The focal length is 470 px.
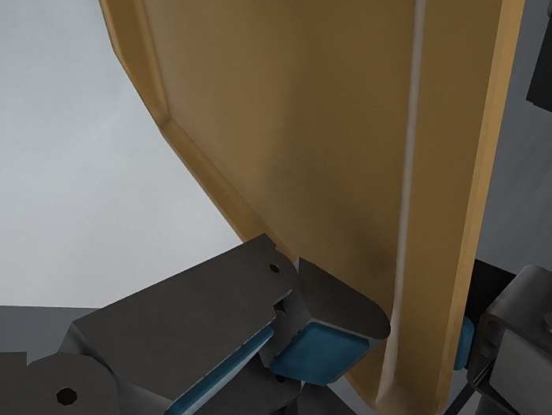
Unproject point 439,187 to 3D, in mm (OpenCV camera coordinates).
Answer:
(31, -4, 88)

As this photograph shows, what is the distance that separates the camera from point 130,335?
0.085 m

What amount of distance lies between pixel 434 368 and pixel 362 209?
7.7 cm

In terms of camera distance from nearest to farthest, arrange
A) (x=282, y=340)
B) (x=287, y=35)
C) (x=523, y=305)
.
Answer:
(x=523, y=305)
(x=282, y=340)
(x=287, y=35)

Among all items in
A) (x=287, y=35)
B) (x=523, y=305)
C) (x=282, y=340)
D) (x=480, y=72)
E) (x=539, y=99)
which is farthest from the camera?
(x=539, y=99)

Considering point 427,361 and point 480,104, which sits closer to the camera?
point 480,104

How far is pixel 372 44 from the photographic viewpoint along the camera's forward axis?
0.461 ft

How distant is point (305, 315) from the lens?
0.116 meters

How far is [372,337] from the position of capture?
120 mm

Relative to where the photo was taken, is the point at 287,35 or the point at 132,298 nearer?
the point at 132,298

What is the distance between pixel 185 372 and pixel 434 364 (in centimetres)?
5.9

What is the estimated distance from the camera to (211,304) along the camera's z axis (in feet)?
0.327

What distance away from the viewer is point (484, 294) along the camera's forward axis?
0.361 ft

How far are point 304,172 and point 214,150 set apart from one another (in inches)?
5.96

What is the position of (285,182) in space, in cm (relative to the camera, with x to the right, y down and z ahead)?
(0.5, -1.2, 24.0)

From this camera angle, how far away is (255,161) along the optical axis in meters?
0.272

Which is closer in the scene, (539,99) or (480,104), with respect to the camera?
(480,104)

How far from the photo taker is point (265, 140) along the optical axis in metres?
0.248

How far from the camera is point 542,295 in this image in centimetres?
10.1

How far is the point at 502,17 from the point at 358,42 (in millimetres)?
85

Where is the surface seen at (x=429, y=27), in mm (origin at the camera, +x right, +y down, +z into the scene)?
(25, -29, 79)

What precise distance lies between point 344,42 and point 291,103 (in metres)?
0.054

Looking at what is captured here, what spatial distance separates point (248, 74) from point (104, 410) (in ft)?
0.634
